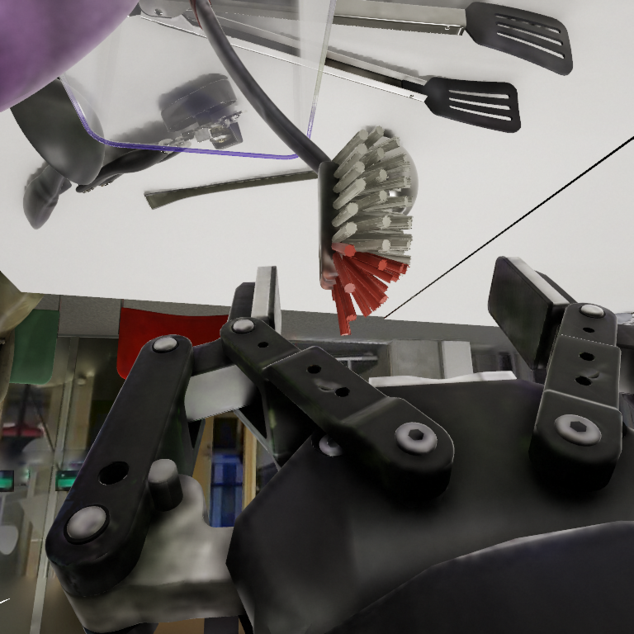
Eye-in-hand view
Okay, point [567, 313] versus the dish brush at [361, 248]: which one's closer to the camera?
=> Pretty sure it's point [567, 313].
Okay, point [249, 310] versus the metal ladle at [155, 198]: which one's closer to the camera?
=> Pretty sure it's point [249, 310].
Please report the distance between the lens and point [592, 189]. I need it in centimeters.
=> About 57.1 centimeters from the camera.
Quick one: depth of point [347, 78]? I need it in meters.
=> Maybe 0.365 meters.
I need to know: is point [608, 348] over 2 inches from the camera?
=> Yes.
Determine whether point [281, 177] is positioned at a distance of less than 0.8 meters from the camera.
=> Yes.
